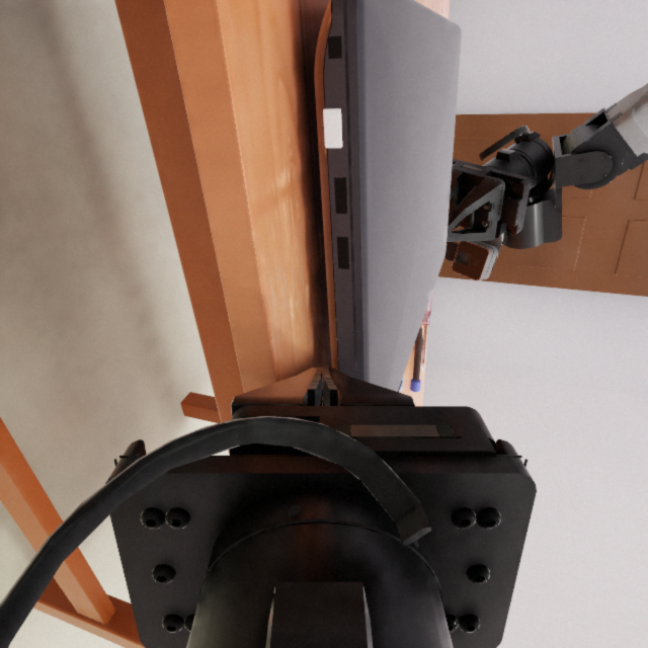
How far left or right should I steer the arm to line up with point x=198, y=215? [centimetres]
left: 5.1 cm
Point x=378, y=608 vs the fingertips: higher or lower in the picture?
lower
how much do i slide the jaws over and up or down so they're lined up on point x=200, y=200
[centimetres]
left: 4.9 cm / up: 7.8 cm
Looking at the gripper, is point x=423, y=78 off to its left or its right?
right
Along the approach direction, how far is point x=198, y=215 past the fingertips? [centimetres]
~0.9 cm
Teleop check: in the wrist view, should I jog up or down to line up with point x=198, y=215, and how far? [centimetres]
up: 7.2 cm
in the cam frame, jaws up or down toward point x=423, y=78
up
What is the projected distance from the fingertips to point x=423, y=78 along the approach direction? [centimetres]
~9.5 cm
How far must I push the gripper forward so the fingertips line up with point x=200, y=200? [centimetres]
~0.7 cm
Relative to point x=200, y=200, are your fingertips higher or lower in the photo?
lower
